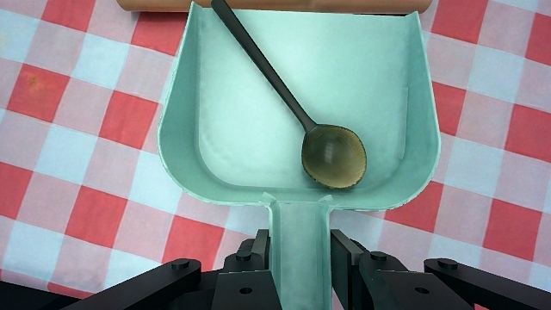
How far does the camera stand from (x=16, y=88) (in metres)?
0.189

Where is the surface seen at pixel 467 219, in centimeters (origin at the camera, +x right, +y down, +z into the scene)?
(15.3, 5.1, 18.4)

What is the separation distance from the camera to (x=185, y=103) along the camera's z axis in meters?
0.127

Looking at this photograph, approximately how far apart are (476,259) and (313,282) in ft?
0.523

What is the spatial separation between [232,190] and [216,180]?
0.012m

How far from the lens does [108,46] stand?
0.194 metres

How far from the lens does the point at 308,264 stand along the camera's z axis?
0.110m

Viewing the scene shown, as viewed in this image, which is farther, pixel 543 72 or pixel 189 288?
pixel 543 72

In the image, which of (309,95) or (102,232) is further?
(102,232)

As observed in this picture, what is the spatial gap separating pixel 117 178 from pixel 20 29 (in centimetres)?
15.2

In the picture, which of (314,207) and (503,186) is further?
(503,186)

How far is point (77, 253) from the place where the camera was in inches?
7.12

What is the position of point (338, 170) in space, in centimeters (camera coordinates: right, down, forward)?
(3.5, 0.9, 12.9)

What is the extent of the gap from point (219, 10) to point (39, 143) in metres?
0.183

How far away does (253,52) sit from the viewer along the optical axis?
134mm

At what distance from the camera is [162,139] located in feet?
0.358

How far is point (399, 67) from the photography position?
0.458 ft
